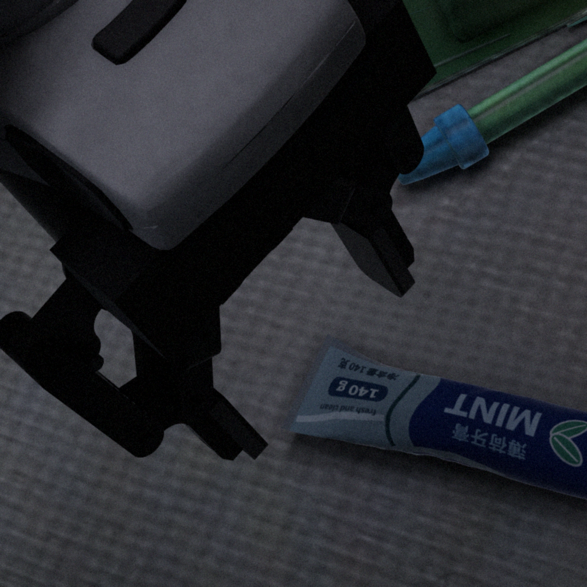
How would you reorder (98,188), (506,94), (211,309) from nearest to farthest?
(98,188)
(211,309)
(506,94)

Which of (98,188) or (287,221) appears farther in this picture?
(287,221)

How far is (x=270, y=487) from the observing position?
0.682 m

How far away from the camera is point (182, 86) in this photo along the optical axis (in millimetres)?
280

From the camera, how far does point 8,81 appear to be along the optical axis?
289mm

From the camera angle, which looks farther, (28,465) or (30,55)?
(28,465)

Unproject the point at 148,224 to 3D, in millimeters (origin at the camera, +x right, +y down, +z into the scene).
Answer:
(-28, -13, 279)

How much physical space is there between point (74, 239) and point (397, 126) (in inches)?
5.92

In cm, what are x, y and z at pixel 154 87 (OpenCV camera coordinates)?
(-2.7, -4.1, 28.1)

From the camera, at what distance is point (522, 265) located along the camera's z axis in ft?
2.266

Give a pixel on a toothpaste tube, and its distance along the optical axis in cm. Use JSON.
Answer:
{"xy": [449, 426], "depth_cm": 63.2}

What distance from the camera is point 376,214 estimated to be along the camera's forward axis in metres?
0.439

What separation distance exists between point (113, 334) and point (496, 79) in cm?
24.1

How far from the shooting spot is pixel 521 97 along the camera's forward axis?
703 mm

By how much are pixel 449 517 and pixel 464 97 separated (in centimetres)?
22.8

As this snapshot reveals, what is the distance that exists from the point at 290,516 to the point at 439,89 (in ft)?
0.791

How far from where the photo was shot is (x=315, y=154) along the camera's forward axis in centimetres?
31.1

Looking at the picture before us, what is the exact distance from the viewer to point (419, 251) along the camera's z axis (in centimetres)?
71.3
